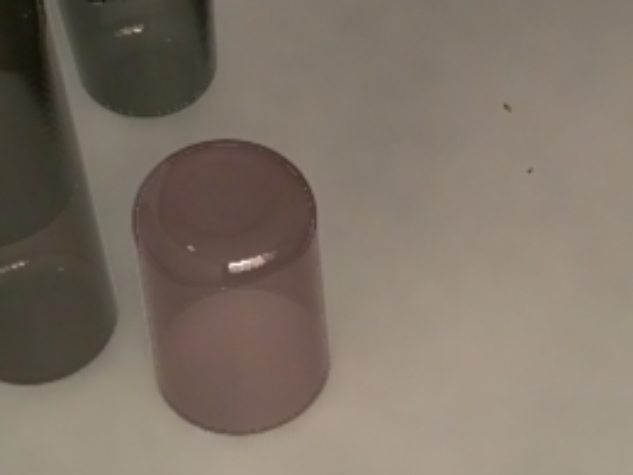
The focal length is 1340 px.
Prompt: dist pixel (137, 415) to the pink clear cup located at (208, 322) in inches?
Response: 3.2

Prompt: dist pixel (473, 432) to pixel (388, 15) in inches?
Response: 9.1

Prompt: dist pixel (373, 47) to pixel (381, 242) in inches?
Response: 4.5

